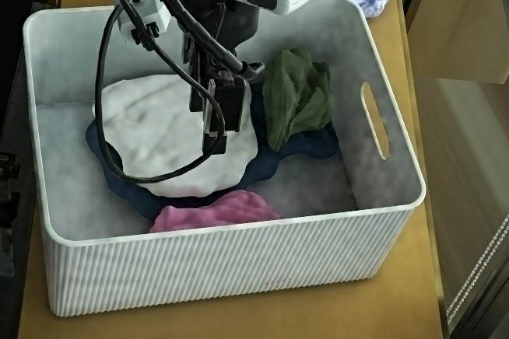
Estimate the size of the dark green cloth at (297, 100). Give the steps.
Physical size ≈ 9.6 cm
Endpoints: (292, 48), (301, 131)
Size in pixels = sqrt((301 - 292)^2 + (131 - 48)^2) = 83 px
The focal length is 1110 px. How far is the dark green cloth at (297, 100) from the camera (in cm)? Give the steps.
Distance = focal length * physical size / size in pixels = 1110 * 9.6 / 83 = 128.4 cm
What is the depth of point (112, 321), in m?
1.143
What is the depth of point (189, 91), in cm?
127.2
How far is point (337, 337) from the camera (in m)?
1.182
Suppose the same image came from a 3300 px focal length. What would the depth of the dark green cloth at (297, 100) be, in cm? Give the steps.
Distance = focal length * physical size / size in pixels = 3300 * 9.6 / 83 = 381.7 cm
